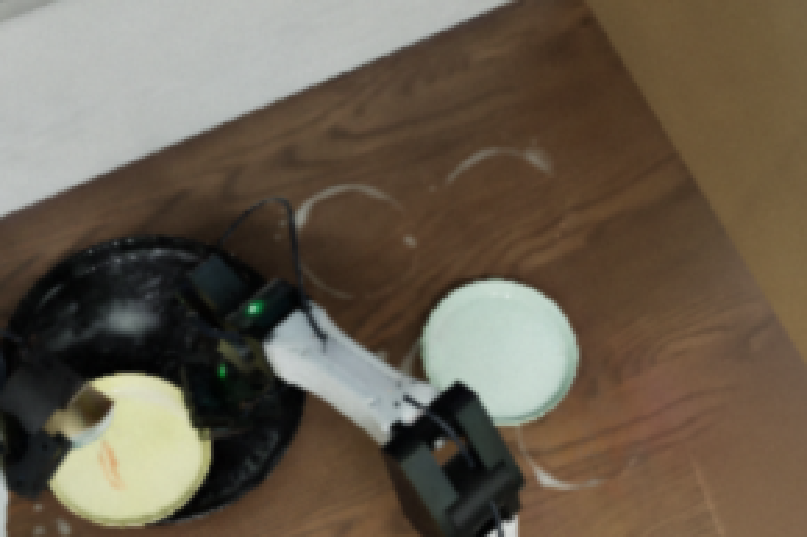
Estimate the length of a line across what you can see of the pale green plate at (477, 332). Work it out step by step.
True size ≈ 18.5 cm
Edge pixels: (437, 308), (569, 389)
Size in the image = sqrt((569 - 437)^2 + (389 - 308)^2) = 155 px
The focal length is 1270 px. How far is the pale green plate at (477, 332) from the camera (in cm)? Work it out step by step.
Distance = focal length * true size / size in the image = 1270 * 18.5 / 155 = 151.6 cm
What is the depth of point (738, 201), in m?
1.554
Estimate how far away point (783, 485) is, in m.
1.510
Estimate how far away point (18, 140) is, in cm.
142.4
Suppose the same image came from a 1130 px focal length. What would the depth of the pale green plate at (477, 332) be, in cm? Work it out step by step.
Distance = focal length * true size / size in the image = 1130 * 18.5 / 155 = 134.9 cm
